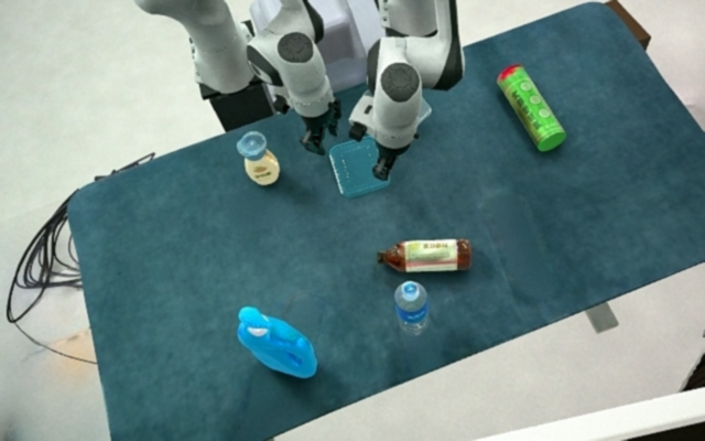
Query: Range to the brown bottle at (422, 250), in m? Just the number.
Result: 1.44
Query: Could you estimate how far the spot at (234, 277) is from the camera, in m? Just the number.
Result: 1.53
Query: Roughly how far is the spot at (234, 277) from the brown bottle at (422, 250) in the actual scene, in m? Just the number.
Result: 0.42
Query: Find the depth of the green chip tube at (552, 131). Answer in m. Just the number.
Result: 1.52
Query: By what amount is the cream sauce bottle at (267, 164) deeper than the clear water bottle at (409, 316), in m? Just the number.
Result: 0.25
